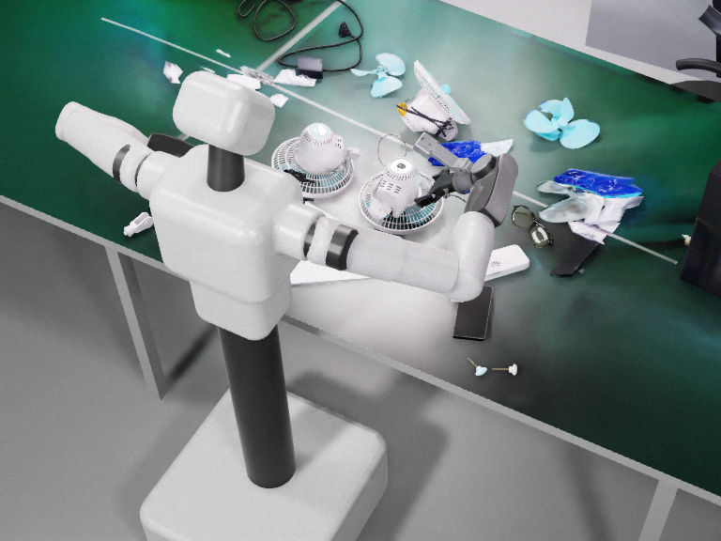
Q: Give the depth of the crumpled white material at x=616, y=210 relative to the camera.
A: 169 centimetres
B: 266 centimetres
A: B
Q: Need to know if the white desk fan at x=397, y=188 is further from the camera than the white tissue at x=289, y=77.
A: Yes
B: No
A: B
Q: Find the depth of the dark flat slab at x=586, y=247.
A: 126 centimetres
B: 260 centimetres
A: B
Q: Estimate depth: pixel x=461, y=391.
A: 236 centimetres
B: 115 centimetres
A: A
